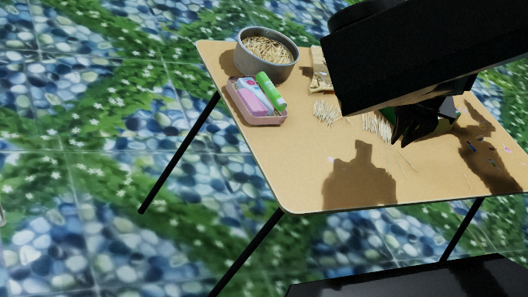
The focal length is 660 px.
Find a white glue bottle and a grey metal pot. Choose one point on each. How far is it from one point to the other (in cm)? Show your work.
White glue bottle: pixel (250, 82), depth ≈ 110.6 cm
Grey metal pot: pixel (247, 68), depth ≈ 114.2 cm
Difference in the image plane ≈ 2.8 cm
Depth difference = 114.2 − 110.6 = 3.6 cm
Total distance = √(difference in the image plane² + depth difference²) = √(2.8² + 3.6²) = 4.6 cm
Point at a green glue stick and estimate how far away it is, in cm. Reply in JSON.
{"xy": [267, 85], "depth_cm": 110.0}
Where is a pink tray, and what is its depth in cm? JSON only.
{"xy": [281, 118], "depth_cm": 107.6}
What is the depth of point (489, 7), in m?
0.590
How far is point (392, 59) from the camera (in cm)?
64.9
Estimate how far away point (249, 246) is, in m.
1.088
